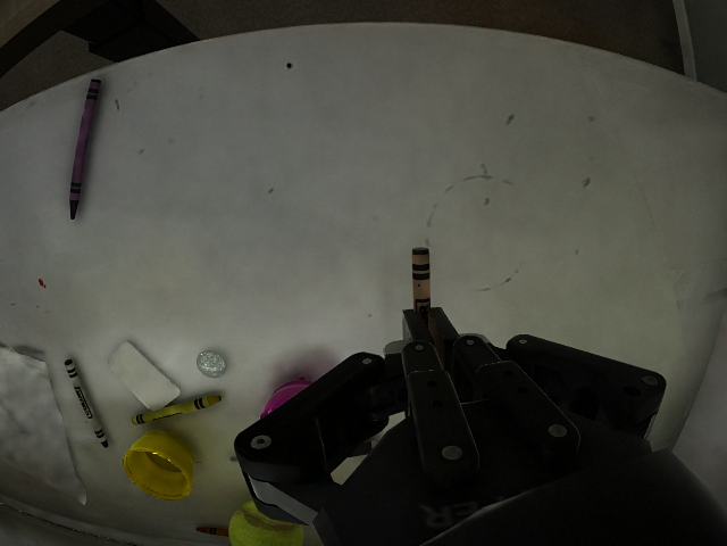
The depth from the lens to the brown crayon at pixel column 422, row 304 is 16.1 cm.
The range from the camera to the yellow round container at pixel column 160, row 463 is 25.1 cm.
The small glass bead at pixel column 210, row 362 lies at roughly 22.3 cm from the camera.
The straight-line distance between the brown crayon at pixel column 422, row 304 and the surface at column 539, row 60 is 17.6 cm.
